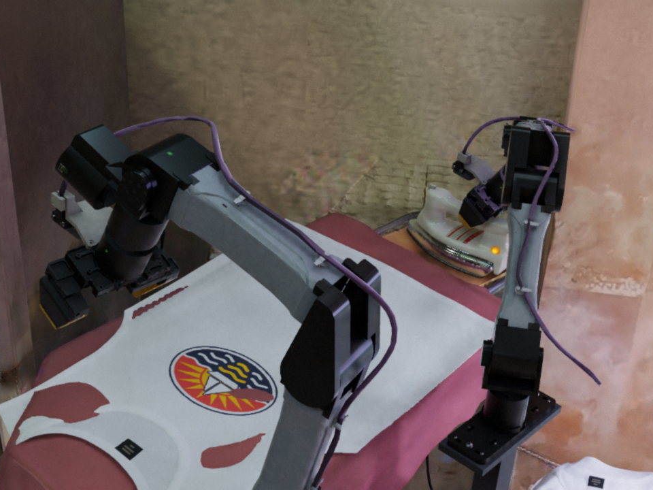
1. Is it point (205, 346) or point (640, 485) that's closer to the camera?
Should be point (205, 346).
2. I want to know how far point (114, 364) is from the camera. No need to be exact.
Roughly 5 feet from the viewpoint.
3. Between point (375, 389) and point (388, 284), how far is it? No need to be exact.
It's about 1 foot.
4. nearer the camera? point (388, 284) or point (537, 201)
Point (537, 201) is nearer.
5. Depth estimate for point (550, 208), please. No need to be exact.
Somewhere near 5 feet.
